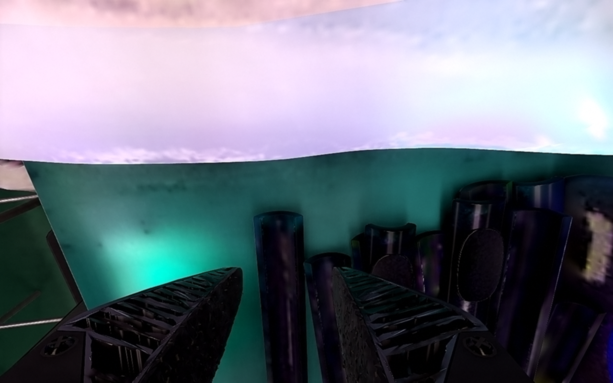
### is the camera less than 8.9 centimeters away from the point at (483, 308)
nope

### Depth comparison between the dark tube near (470, 288) and the point at (57, 289): which is farther?
I'd go with the point at (57, 289).

### Let me know the depth of the point at (186, 204). (in centimeters)
It's roughly 13.8 centimeters from the lens.

### Depth of the point at (40, 305) from the viewer? (in centimeters)
It's roughly 104.3 centimeters from the lens.

### Find the depth of the point at (484, 181). (in centimeters)
Depth: 13.3 centimeters.

